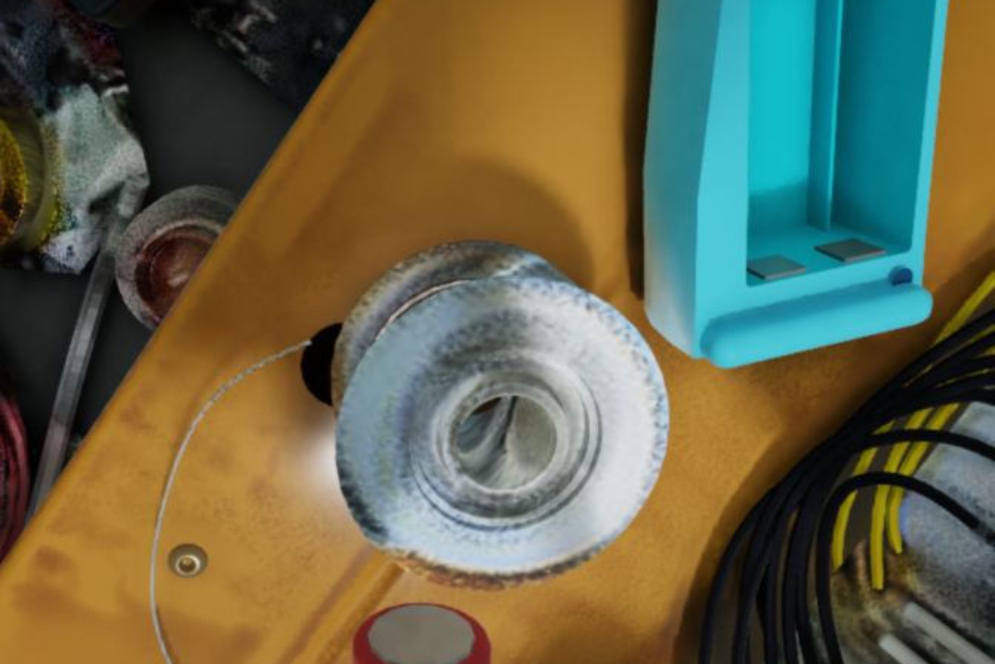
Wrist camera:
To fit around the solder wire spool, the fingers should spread 2.5 inches.
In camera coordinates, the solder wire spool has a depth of 5.1 inches.
